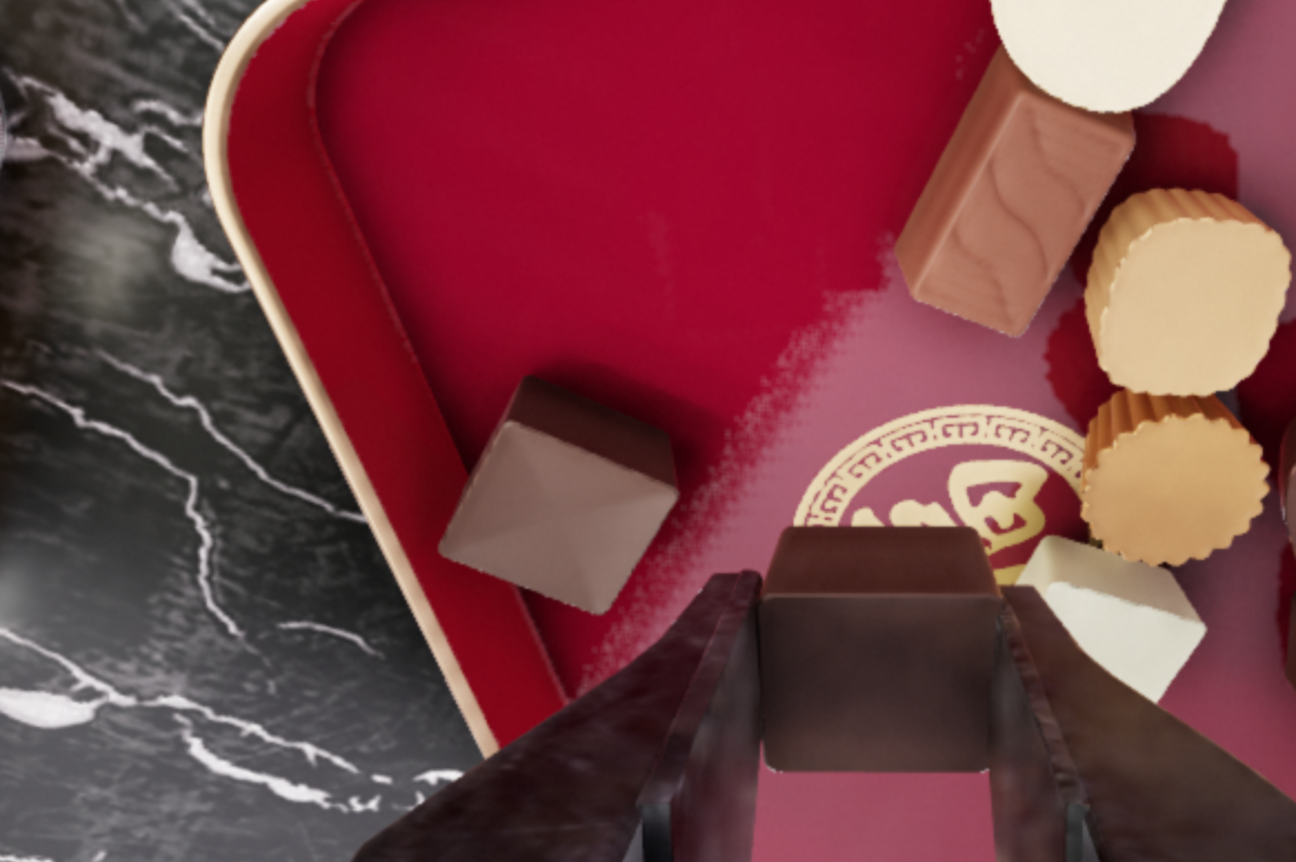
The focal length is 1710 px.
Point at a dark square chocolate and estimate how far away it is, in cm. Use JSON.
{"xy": [923, 598], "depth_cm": 19.0}
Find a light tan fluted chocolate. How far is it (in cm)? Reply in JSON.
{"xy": [1163, 305], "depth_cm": 23.6}
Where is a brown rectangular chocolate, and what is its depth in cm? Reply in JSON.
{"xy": [1032, 149], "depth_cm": 22.4}
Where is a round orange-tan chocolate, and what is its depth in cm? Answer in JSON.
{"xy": [1139, 465], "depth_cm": 25.0}
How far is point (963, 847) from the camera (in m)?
0.327
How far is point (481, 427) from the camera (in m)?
0.262
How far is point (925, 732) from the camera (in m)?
0.204
